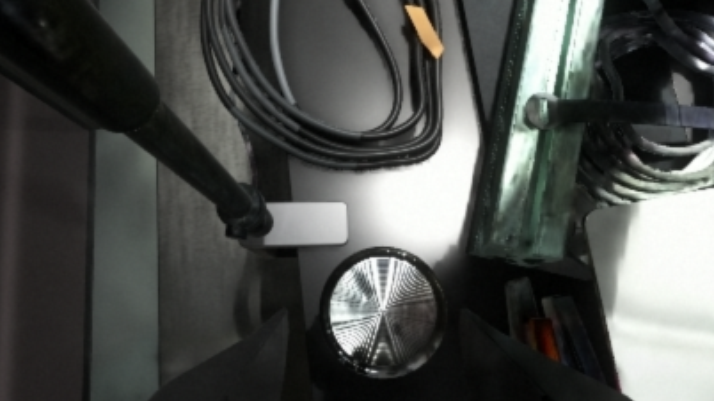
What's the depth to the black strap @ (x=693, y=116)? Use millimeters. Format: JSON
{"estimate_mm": 230}
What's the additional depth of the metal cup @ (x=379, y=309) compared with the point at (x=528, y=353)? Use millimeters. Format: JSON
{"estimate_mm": 55}
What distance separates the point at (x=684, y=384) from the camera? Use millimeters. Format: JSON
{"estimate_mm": 177}
